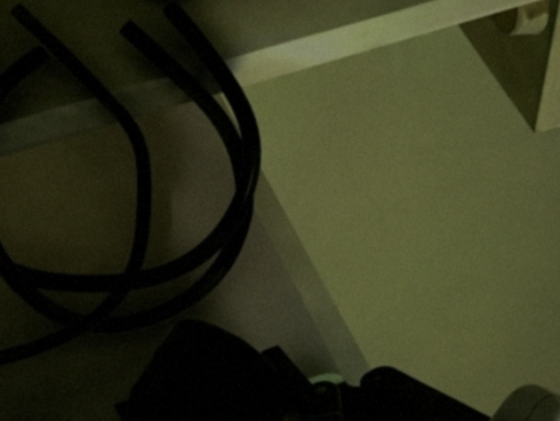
distance between the surface at (401, 26) and the surface at (313, 383):
20 cm
estimated depth of the surface at (351, 327):
126 cm
camera distance the surface at (233, 78) minus the surface at (313, 383):
9 cm
the surface at (401, 26) camera distance:
61 cm
